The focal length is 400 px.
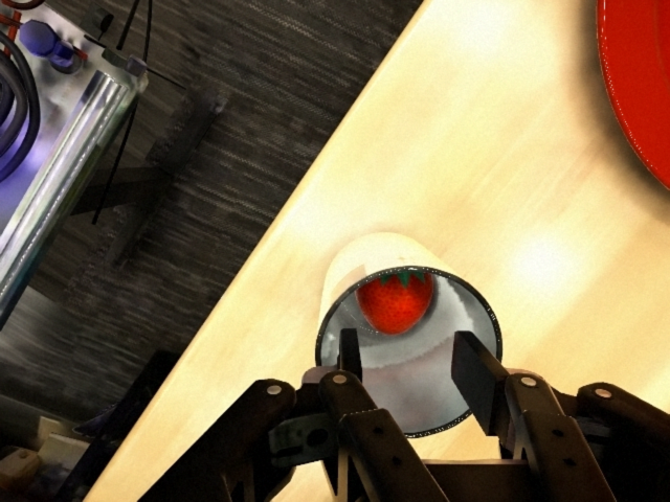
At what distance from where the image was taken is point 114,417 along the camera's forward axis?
40.37 inches

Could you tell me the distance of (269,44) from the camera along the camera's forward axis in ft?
3.668

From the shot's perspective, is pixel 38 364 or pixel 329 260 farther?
pixel 38 364

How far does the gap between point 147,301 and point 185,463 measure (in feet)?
4.425

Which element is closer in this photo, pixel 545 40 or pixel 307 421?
pixel 307 421

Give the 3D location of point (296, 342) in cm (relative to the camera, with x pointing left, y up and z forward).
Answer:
(2.5, -5.9, 25.9)

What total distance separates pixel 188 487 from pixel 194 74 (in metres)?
1.247

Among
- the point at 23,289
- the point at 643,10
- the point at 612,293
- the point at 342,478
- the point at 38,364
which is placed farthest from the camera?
the point at 38,364

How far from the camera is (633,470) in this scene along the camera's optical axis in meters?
0.109

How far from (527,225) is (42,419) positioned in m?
1.554

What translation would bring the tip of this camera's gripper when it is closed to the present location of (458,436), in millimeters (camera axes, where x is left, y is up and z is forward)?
(-56, -87, 110)

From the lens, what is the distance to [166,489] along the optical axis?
76 mm

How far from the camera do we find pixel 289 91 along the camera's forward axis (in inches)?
45.13

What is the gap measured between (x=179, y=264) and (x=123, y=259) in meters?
0.162

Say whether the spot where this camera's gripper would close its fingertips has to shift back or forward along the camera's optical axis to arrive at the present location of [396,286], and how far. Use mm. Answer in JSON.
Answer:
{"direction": "forward", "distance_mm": 33}

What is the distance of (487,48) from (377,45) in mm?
1006

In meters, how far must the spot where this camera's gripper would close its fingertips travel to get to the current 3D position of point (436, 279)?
0.080

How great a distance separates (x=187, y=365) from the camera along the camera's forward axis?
262 millimetres

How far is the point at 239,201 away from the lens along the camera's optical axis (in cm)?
122.0

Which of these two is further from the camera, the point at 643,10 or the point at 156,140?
the point at 156,140

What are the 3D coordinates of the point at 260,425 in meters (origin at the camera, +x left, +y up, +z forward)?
(0.018, -0.042, 0.097)

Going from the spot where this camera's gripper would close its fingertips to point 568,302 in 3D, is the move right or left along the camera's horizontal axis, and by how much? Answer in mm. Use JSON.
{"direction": "right", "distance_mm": 119}

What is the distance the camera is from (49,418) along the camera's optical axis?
4.154 feet

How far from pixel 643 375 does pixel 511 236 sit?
0.134 m

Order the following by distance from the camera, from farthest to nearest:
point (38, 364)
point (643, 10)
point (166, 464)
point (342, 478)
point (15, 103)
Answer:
point (38, 364)
point (15, 103)
point (166, 464)
point (643, 10)
point (342, 478)

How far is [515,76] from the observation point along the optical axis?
0.225m

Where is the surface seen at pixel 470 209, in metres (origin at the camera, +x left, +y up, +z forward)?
(-0.081, 0.025, 0.241)
